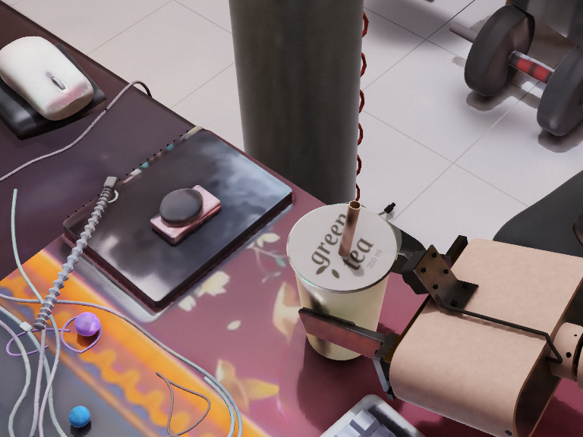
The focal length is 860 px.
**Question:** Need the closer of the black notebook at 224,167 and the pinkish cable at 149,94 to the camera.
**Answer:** The black notebook

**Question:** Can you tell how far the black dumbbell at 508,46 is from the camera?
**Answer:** 188.9 cm

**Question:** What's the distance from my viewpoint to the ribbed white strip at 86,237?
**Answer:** 79.6 cm

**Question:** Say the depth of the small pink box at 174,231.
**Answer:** 79.9 cm

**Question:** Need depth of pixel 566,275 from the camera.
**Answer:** 59.9 cm

